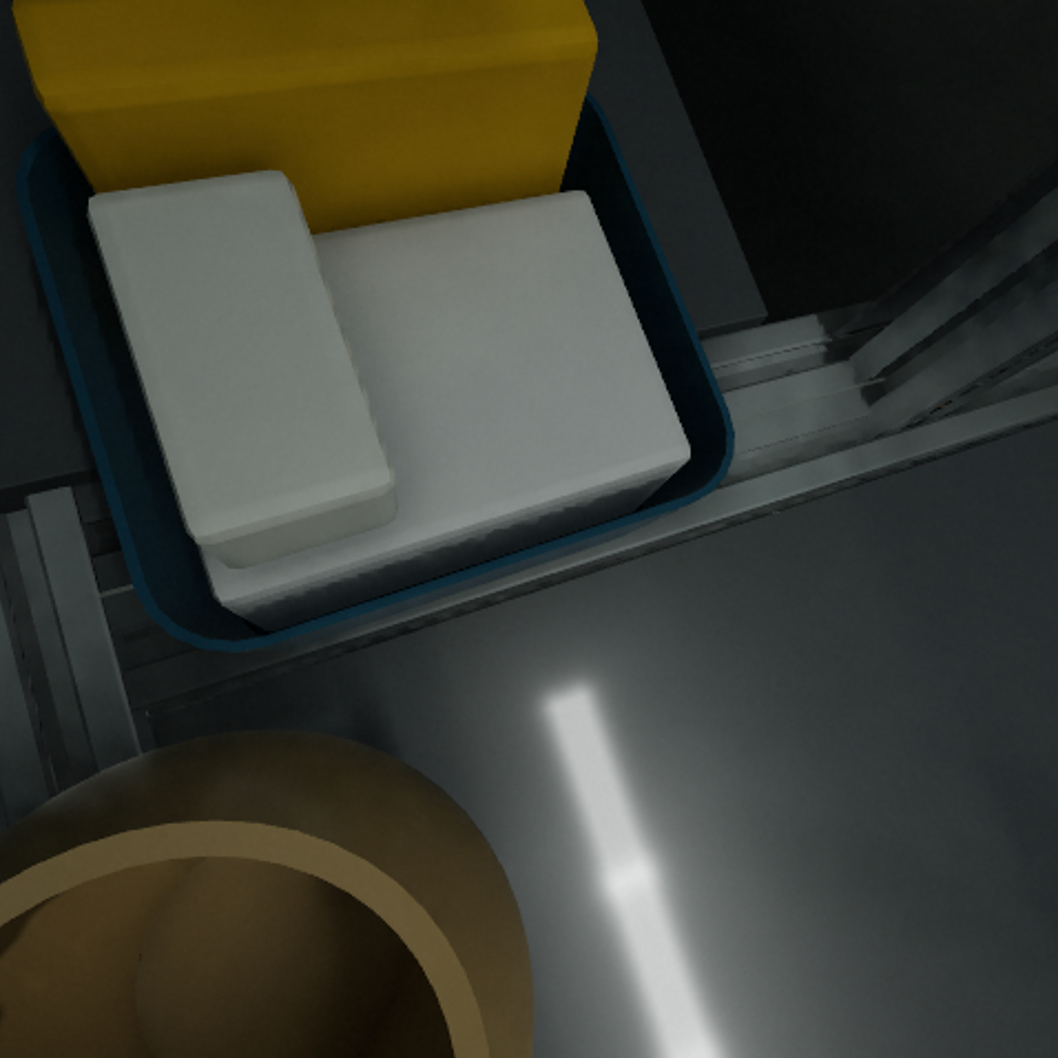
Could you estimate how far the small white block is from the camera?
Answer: 0.127 metres
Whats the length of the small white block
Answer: 0.066 metres
